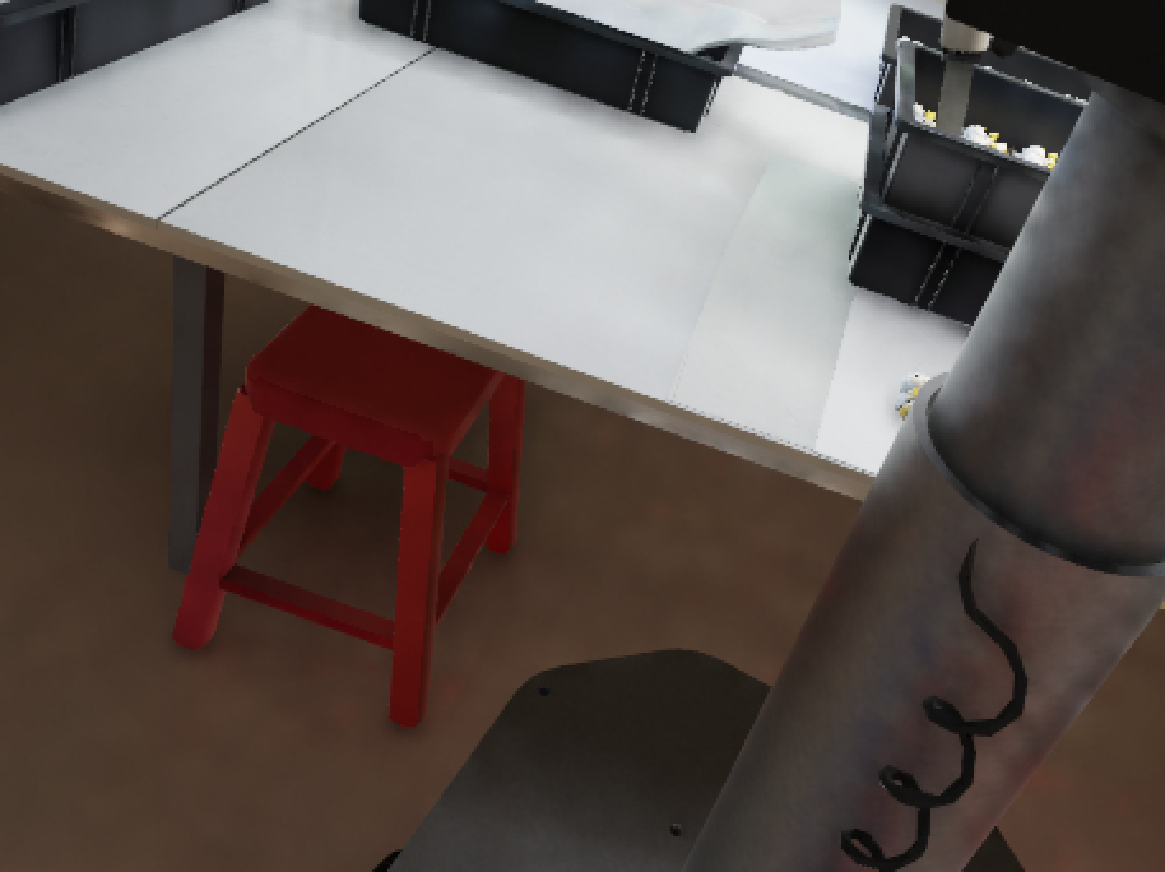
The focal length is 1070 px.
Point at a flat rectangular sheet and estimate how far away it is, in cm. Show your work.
Pixel: (753, 307)
Edges: (713, 276), (845, 320)
Size in pixels = √((845 − 713)² + (320 − 276)²) = 139 px
Physical size ≈ 12.9 cm
Depth = focal length × physical size ÷ size in pixels = 1070 × 12.9 ÷ 139 = 99.3 cm
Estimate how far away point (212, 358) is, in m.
1.29
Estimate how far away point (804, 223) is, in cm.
114.4
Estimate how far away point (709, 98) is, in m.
1.24
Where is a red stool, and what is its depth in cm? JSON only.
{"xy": [332, 363], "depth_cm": 122.2}
